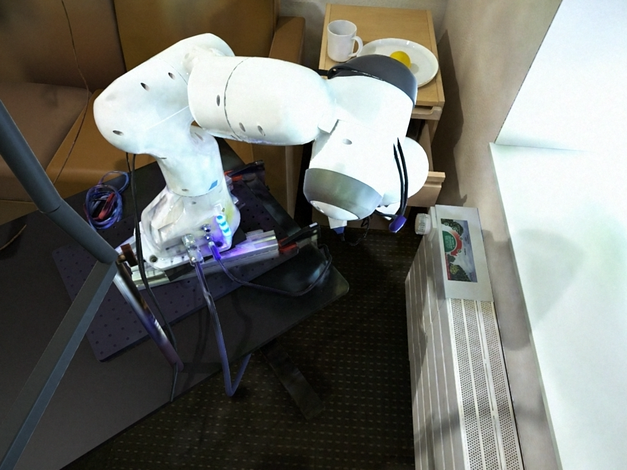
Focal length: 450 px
Before the grasp: does the white mug fit within a 170 mm grip aperture? Write 1 for yes and 0 for no.
1
